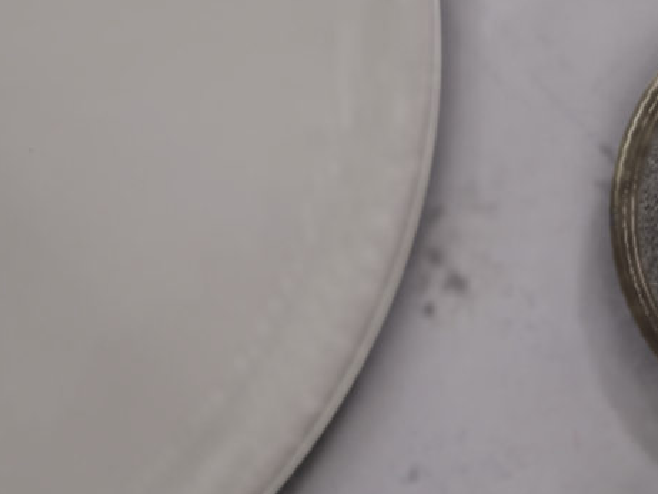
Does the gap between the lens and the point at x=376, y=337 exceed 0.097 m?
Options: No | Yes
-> Yes
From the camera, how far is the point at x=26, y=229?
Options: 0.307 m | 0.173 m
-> 0.173 m
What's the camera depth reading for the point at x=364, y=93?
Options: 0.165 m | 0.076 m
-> 0.165 m
